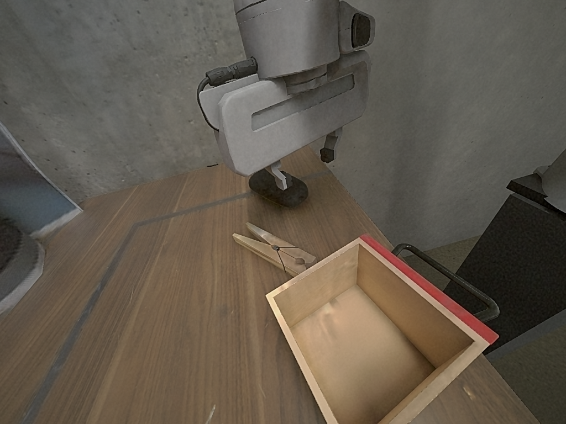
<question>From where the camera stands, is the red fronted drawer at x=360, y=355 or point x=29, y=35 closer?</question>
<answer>The red fronted drawer at x=360, y=355.</answer>
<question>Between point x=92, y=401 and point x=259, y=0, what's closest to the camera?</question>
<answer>Point x=259, y=0.</answer>
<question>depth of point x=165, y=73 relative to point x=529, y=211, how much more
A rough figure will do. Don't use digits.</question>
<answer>Eighteen centimetres.</answer>
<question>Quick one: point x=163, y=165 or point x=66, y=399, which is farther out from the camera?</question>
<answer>Point x=163, y=165.</answer>
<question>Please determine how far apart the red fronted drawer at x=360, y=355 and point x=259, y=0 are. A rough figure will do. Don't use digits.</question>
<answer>Thirty-two centimetres.</answer>
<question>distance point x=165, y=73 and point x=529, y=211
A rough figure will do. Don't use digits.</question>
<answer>Seventy-nine centimetres.</answer>
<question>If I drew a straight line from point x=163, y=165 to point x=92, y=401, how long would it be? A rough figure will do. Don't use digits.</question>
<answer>Fifty-seven centimetres.</answer>
